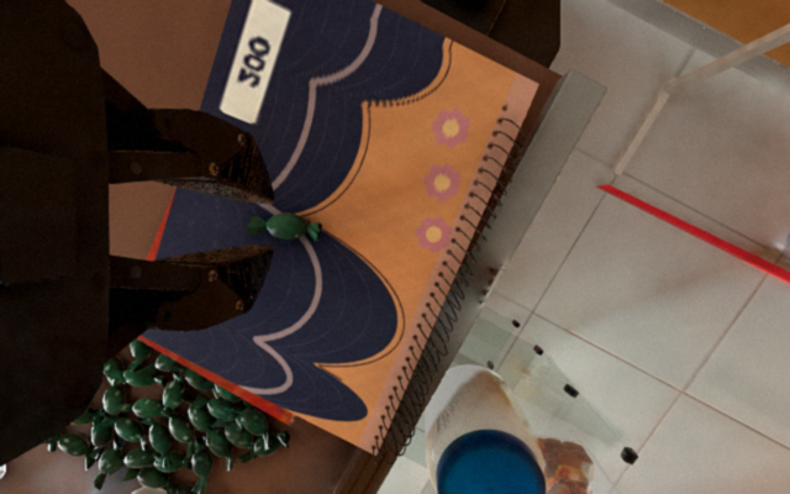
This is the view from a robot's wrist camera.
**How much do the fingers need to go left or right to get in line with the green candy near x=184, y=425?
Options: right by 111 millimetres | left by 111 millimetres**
left by 111 millimetres

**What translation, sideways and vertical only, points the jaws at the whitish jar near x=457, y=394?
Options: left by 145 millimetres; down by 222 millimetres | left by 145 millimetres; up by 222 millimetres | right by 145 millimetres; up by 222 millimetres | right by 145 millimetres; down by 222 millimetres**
right by 145 millimetres; down by 222 millimetres

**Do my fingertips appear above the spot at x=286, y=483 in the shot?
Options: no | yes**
yes

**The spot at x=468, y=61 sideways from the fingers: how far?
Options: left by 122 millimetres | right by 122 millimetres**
right by 122 millimetres

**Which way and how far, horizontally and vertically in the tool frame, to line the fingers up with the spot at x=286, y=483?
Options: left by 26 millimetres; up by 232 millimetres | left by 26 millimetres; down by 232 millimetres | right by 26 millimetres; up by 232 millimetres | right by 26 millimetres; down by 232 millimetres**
left by 26 millimetres; down by 232 millimetres

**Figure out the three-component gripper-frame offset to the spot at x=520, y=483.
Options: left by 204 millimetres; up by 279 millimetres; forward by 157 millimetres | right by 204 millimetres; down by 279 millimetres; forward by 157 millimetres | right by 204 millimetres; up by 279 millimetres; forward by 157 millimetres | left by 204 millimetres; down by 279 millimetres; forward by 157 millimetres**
right by 204 millimetres; down by 279 millimetres; forward by 157 millimetres

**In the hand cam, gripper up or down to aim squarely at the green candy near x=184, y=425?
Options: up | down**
down

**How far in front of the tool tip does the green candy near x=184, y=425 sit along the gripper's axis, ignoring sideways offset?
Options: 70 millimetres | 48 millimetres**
70 millimetres

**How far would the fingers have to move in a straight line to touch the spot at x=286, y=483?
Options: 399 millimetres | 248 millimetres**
248 millimetres

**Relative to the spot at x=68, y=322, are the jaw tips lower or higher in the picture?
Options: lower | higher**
higher

